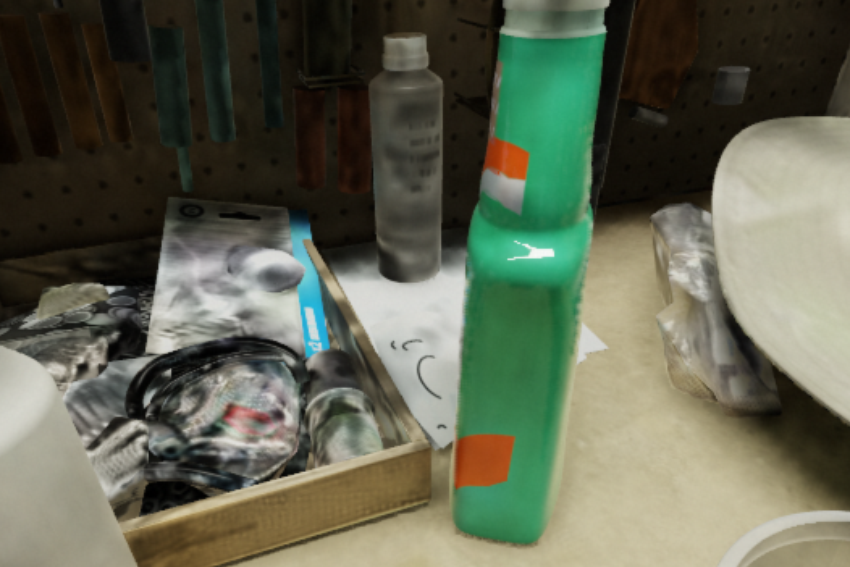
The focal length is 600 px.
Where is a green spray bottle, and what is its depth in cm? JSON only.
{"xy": [496, 459], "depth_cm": 25.4}
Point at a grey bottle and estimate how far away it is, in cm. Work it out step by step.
Position in the image: (412, 134)
Edges: (405, 71), (405, 282)
Size in the image = 282 − 71 = 211 px
Physical size ≈ 14.9 cm
Distance from the camera = focal length × physical size / size in the image = 600 × 14.9 / 211 = 42.4 cm
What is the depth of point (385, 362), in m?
0.337
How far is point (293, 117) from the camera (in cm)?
46.4
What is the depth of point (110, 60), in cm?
39.4
